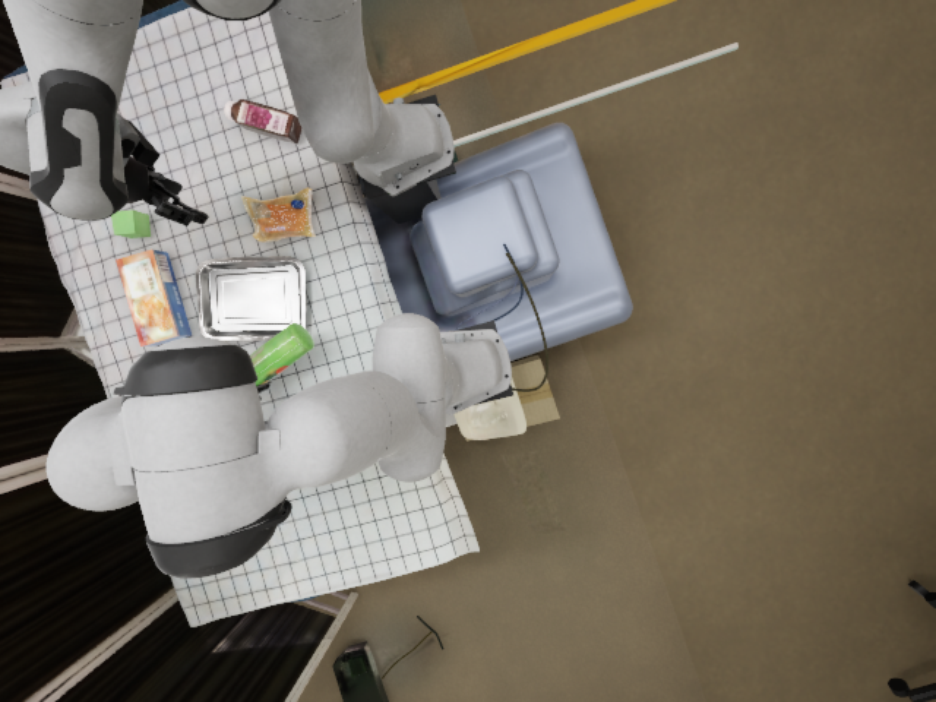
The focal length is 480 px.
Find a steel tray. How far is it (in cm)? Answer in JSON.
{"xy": [249, 307], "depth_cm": 109.6}
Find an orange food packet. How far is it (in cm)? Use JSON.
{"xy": [294, 209], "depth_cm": 105.2}
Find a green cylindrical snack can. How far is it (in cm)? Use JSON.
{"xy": [290, 347], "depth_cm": 97.1}
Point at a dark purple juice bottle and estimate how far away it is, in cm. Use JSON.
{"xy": [268, 125], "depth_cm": 101.5}
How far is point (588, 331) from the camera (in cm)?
139.0
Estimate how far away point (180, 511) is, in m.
0.400
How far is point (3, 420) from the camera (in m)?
1.326
